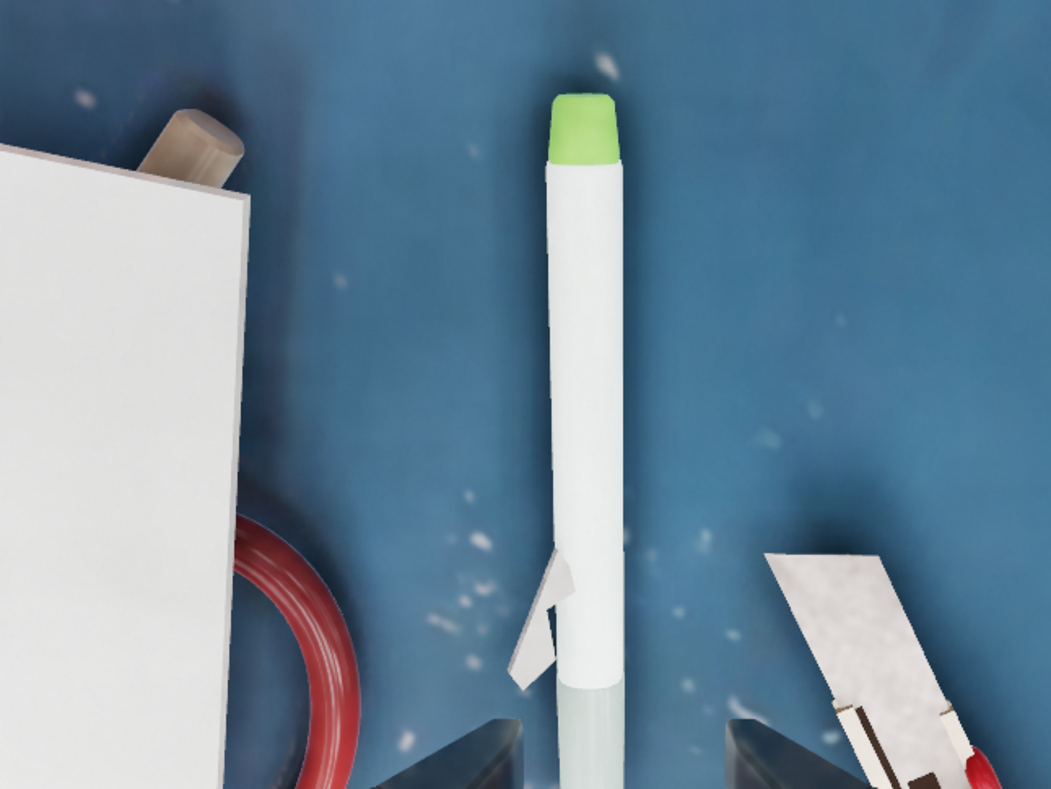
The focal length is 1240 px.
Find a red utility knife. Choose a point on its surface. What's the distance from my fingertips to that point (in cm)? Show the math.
Where the fingertips would meet: at (624, 742), depth ≈ 16.8 cm
Red utility knife: at (905, 729), depth ≈ 21.2 cm
Forward = object depth − fingertip depth = 21.2 − 16.8 = 4.4 cm
Right of the fingertips ≈ 4.8 cm
Down from the fingertips ≈ 1.2 cm
Total distance = √(forward² + right² + down²) = √(4.4² + 4.8² + 1.2²) = 6.6 cm
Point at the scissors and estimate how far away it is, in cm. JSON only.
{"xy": [314, 638], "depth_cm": 20.4}
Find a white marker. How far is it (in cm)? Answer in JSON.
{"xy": [591, 314], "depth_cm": 18.9}
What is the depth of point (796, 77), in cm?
19.2
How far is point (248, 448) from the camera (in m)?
0.208
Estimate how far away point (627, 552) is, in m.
0.212
